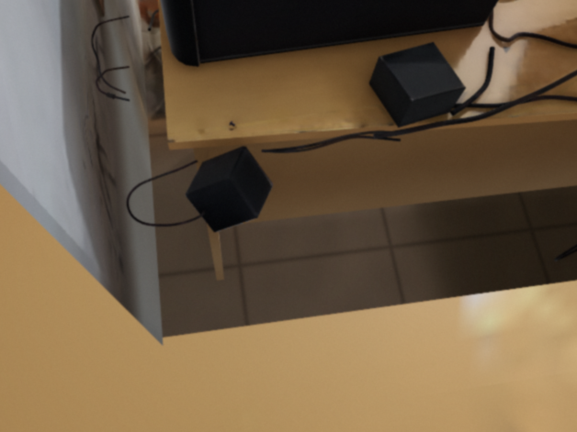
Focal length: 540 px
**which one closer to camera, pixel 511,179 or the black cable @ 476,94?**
The black cable @ 476,94 is nearer the lens.

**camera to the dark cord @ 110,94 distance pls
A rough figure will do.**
26 inches or so.

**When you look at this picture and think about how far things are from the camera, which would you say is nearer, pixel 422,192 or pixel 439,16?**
Pixel 439,16 sits closer.

